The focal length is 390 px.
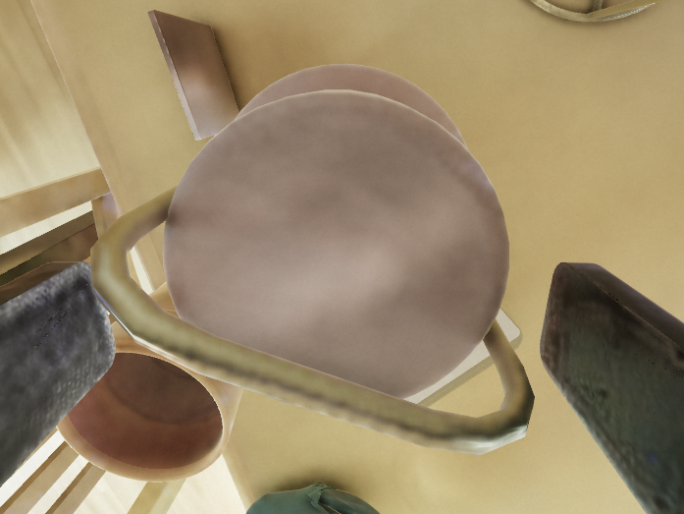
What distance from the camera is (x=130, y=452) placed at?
0.272 metres

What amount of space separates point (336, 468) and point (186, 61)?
0.414 metres

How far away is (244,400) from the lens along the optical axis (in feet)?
1.335

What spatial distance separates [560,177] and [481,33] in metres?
0.125

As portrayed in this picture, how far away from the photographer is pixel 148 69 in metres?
0.281

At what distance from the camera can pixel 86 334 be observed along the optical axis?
0.236 ft

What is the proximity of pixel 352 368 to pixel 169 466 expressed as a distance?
0.256 meters

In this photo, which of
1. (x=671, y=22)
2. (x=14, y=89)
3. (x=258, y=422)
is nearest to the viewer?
(x=671, y=22)

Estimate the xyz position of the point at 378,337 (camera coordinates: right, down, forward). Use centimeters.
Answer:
(0.6, 1.4, 6.8)

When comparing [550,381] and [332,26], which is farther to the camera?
[550,381]

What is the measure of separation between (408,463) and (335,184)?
0.450 m

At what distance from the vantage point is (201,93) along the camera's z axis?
9.38 inches

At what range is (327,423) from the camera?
416mm

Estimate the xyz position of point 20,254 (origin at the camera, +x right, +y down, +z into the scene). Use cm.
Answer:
(-52.7, -0.7, 66.3)

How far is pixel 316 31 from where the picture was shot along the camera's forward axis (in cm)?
26.7

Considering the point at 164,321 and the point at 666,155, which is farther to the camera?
the point at 666,155

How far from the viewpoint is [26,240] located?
1.161 m
